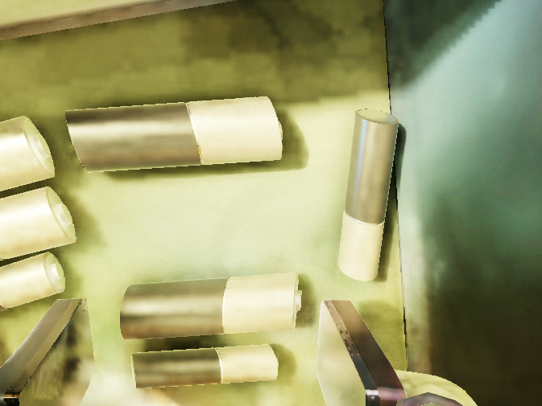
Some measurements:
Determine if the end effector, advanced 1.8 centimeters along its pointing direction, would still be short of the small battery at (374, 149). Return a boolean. False
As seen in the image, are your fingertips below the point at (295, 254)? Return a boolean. True
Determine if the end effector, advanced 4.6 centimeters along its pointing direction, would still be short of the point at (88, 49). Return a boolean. False
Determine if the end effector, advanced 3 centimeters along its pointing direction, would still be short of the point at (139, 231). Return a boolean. False
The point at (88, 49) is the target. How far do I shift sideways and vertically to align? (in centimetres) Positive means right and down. -2.9, -6.7
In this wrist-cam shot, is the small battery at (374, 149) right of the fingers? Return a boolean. True
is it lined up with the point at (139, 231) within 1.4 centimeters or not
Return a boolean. False
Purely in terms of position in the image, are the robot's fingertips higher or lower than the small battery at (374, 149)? Lower
